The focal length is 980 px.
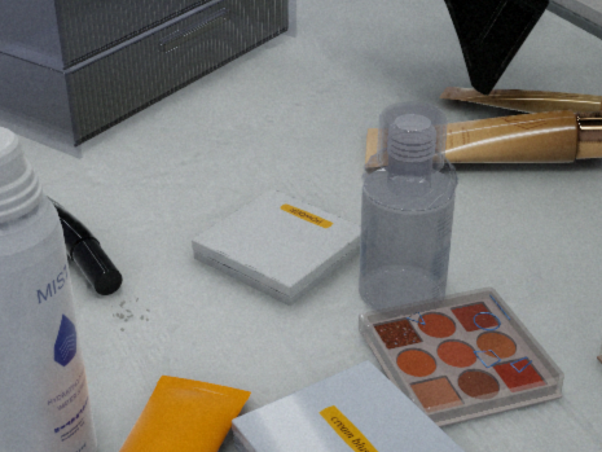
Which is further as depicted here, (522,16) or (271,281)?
(522,16)

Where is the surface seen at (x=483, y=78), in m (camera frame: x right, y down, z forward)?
(0.120, -0.097, 0.648)

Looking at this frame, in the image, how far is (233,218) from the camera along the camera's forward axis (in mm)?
550

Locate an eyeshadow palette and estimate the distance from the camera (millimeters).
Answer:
(440, 359), 450 millimeters

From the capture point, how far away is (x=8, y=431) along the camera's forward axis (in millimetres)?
381

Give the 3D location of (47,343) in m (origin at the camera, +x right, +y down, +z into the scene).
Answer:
(-0.095, 0.044, 0.364)

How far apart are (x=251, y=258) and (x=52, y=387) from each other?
16.5 centimetres

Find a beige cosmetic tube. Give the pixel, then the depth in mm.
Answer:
(536, 141), 606 mm

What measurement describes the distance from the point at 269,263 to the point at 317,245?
30 mm

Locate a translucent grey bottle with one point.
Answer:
(395, 222)

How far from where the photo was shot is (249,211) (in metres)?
0.555

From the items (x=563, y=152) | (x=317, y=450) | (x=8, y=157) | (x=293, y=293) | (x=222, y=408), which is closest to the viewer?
(x=8, y=157)

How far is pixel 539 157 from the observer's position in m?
0.611

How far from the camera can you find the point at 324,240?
53.1cm

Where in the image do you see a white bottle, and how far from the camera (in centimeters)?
[53, 409], 38.0 centimeters

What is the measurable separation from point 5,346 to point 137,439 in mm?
73

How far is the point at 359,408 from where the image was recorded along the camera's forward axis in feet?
1.375

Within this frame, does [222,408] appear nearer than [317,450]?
No

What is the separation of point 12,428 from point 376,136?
13.45 inches

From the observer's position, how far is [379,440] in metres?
0.403

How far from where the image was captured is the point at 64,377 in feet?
1.239

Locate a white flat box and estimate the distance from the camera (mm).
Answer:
(301, 246), 526 mm
